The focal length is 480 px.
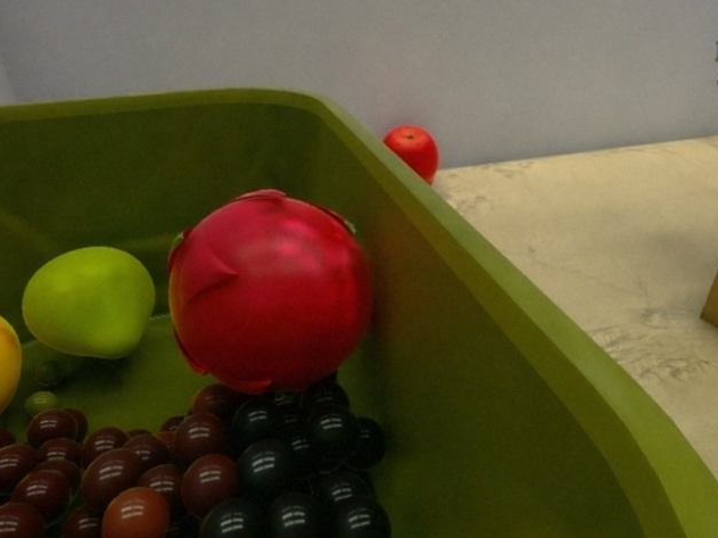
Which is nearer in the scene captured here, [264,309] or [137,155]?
[264,309]

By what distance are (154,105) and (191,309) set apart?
0.642ft

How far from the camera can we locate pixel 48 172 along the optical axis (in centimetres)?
31.7

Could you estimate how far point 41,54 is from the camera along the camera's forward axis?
49.3 cm

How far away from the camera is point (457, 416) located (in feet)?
0.455

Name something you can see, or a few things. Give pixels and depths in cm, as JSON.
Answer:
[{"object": "green fruit", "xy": [83, 297], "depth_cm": 27.4}, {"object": "red fruit", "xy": [271, 297], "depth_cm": 16.8}]

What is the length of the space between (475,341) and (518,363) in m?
0.020

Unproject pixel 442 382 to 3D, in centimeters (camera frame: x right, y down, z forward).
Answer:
(2.5, 3.5, 14.8)

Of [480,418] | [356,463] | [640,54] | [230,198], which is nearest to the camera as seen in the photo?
[480,418]

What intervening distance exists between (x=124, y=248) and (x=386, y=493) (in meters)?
0.251

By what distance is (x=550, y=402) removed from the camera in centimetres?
9.7

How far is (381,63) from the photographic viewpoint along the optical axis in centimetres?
57.7

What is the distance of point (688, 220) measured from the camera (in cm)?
50.9

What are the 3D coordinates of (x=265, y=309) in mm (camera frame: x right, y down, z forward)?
(-32, 14, 169)

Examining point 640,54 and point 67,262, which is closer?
point 67,262

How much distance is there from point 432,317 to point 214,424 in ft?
0.336

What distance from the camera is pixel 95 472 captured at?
0.607 feet

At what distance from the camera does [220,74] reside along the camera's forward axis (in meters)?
0.541
